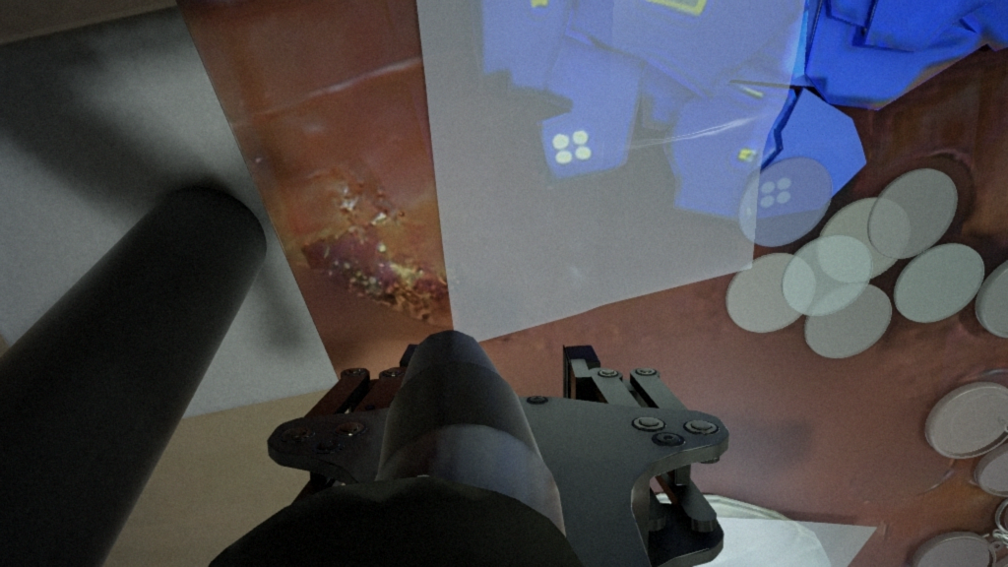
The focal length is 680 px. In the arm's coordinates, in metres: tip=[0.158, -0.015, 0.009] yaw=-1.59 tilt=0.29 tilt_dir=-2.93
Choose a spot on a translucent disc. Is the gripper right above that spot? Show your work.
Translucent disc: pixel (801, 189)
Where the gripper would land: (489, 271)
Gap right in the image ≈ 0.116 m
Gap up in the image ≈ 0.031 m
Image right, in the arm's axes = (cos(yaw), sin(yaw)) = (cos(-1.59), sin(-1.59)) = (-0.019, -1.000)
Image up, in the arm's axes = (-sin(yaw), cos(yaw)) = (1.000, -0.019)
Move = gap right × image right + gap up × image up = 0.116 × (-0.019, -1.000) + 0.031 × (1.000, -0.019) = (0.029, -0.117) m
New position = tip + move = (0.158, -0.015) + (0.029, -0.117) = (0.187, -0.132) m
Length of the move = √(0.029² + (-0.117)²) = 0.121 m
Lined up (within 0.02 m)? 0.121 ≥ 0.02, so no
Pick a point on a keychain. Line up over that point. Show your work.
Keychain: pixel (955, 424)
Where the gripper would land: (489, 271)
Gap right in the image ≈ 0.216 m
Gap up in the image ≈ -0.089 m
Image right, in the arm's axes = (cos(yaw), sin(yaw)) = (cos(-1.59), sin(-1.59)) = (-0.019, -1.000)
Image up, in the arm's axes = (-sin(yaw), cos(yaw)) = (1.000, -0.019)
Move = gap right × image right + gap up × image up = 0.216 × (-0.019, -1.000) + (-0.089) × (1.000, -0.019) = (-0.093, -0.214) m
New position = tip + move = (0.158, -0.015) + (-0.093, -0.214) = (0.065, -0.229) m
Length of the move = √((-0.093)² + (-0.214)²) = 0.233 m
Lined up before moving (within 0.02 m)? 0.233 ≥ 0.02, so no
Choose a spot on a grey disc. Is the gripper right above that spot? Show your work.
Grey disc: pixel (951, 272)
Where the gripper would land: (489, 271)
Gap right in the image ≈ 0.190 m
Gap up in the image ≈ -0.008 m
Image right, in the arm's axes = (cos(yaw), sin(yaw)) = (cos(-1.59), sin(-1.59)) = (-0.019, -1.000)
Image up, in the arm's axes = (-sin(yaw), cos(yaw)) = (1.000, -0.019)
Move = gap right × image right + gap up × image up = 0.190 × (-0.019, -1.000) + (-0.008) × (1.000, -0.019) = (-0.012, -0.190) m
New position = tip + move = (0.158, -0.015) + (-0.012, -0.190) = (0.146, -0.205) m
Length of the move = √((-0.012)² + (-0.190)²) = 0.190 m
Lined up (within 0.02 m)? 0.190 ≥ 0.02, so no
